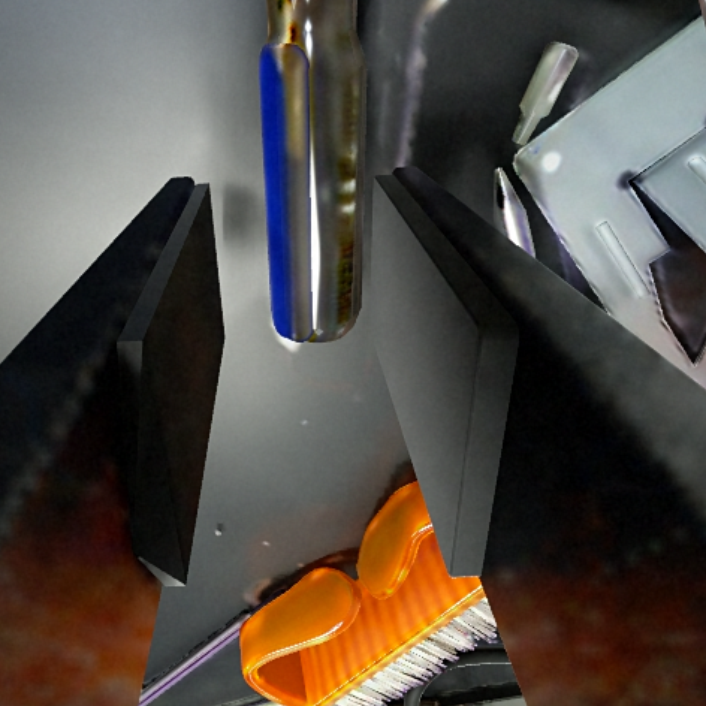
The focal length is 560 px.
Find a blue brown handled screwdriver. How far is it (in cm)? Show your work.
Location: (302, 205)
Edge pixels: (259, 83), (366, 83)
Span in pixels = 366 - 259 = 107 px
Actual span ≈ 1.8 cm
Depth = focal length · actual span / span in pixels = 560 · 1.8 / 107 = 9.4 cm
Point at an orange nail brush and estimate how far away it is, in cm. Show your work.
Location: (343, 640)
Edge pixels: (322, 566), (406, 691)
Span in pixels = √((406 - 322)² + (691 - 566)²) = 151 px
Actual span ≈ 4.3 cm
Depth = focal length · actual span / span in pixels = 560 · 4.3 / 151 = 15.9 cm
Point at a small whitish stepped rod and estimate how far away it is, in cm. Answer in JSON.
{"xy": [542, 100], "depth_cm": 10.1}
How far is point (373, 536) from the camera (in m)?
0.147
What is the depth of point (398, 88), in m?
0.105
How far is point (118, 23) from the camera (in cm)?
10.0
